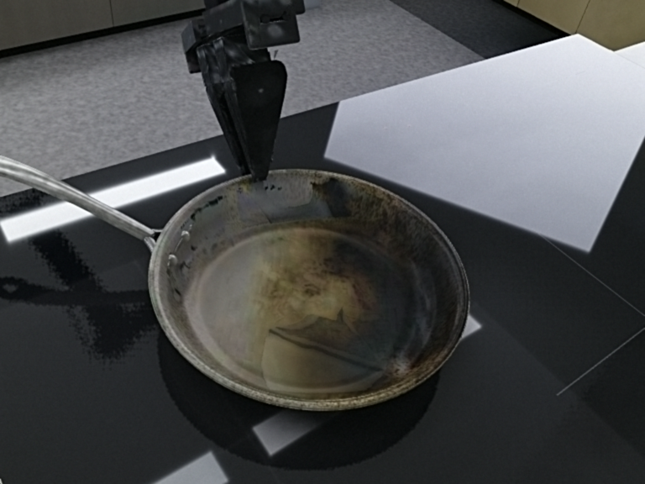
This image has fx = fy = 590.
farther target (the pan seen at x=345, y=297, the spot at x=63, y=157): The spot at x=63, y=157.
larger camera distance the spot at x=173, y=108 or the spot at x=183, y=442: The spot at x=173, y=108.
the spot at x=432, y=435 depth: 0.345 meters.
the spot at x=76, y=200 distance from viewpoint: 0.377 meters.
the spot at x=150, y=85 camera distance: 2.222 meters.
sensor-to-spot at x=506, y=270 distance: 0.453 meters.
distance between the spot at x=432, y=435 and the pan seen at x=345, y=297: 0.111 meters.
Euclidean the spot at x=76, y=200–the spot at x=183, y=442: 0.168 meters.
